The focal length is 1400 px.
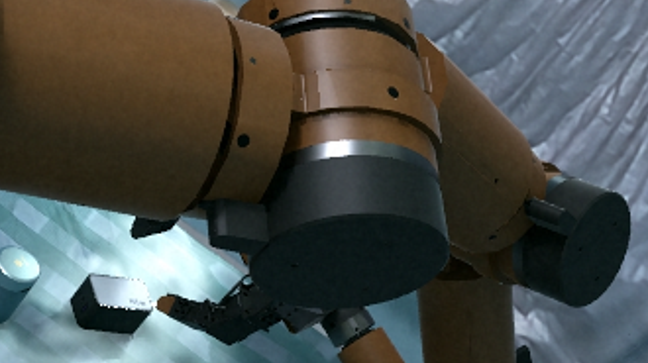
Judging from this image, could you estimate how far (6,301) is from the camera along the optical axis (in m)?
1.263

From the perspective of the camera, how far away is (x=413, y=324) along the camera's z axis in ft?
6.671

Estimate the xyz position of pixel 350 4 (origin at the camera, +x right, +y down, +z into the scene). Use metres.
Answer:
(0.016, -0.109, 0.868)

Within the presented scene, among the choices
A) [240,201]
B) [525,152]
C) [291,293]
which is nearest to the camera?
[240,201]

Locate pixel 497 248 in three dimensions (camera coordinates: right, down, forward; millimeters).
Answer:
(135, 52, 1086)

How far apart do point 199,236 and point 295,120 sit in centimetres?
125.8

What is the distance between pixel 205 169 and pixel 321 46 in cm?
12.1

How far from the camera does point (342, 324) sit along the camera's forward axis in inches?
51.27

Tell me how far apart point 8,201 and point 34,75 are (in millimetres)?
715

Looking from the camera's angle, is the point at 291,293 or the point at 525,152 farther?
the point at 525,152

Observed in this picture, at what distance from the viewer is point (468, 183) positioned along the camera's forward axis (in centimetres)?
99.9

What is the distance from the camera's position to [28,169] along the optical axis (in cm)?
74.9

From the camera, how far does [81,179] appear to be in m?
0.763

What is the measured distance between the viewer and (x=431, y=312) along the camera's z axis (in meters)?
1.221

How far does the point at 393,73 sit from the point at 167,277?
2.214 feet

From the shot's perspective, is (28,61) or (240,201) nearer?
(28,61)

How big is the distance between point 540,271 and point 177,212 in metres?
0.382

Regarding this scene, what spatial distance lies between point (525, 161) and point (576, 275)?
0.356 ft

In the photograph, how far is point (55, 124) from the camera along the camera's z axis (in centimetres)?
73.4

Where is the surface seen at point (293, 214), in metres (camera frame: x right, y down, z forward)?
(-0.017, 0.019, 0.801)

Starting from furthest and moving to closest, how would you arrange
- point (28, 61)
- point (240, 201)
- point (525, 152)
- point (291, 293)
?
point (525, 152)
point (291, 293)
point (240, 201)
point (28, 61)

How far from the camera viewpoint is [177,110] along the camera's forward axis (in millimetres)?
761
